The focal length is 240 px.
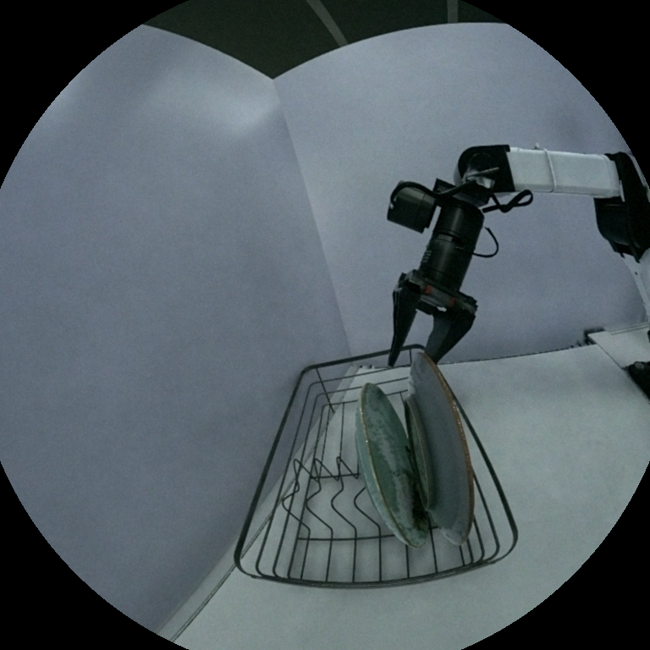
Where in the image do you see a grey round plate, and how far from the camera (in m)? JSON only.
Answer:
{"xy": [440, 451], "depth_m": 0.144}

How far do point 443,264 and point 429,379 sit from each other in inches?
5.17

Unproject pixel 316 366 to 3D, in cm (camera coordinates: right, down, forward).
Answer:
(-1.7, 8.7, 49.8)

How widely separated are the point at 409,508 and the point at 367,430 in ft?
0.404

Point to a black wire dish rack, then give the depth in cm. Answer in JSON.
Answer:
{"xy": [338, 586], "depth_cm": 10.6}

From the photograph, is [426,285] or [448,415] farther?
[426,285]

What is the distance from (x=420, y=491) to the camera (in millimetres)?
222

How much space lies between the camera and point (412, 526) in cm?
18.8

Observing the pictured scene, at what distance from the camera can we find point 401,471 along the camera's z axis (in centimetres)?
26.3

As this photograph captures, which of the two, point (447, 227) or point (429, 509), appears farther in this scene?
point (447, 227)

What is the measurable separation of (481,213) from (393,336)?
182mm

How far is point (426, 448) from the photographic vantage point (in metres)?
0.167

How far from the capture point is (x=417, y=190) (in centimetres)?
23.8

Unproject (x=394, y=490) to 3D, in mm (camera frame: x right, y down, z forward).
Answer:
(74, 176, 209)

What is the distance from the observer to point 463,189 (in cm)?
19.3

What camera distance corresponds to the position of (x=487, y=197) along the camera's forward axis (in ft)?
0.629

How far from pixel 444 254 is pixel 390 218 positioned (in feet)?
0.265

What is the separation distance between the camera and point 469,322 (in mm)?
216

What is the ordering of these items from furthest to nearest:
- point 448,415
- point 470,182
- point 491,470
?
1. point 470,182
2. point 491,470
3. point 448,415
